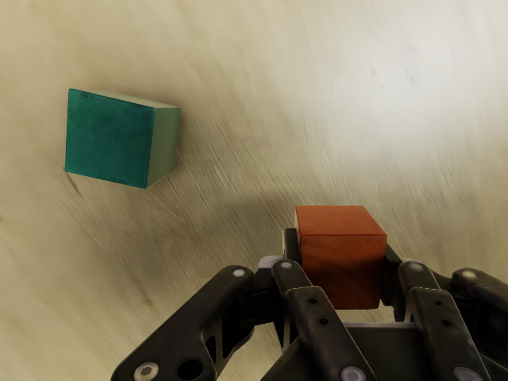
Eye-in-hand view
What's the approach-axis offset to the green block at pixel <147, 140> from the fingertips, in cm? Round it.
3
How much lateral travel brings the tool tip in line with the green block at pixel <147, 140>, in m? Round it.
left 0.11
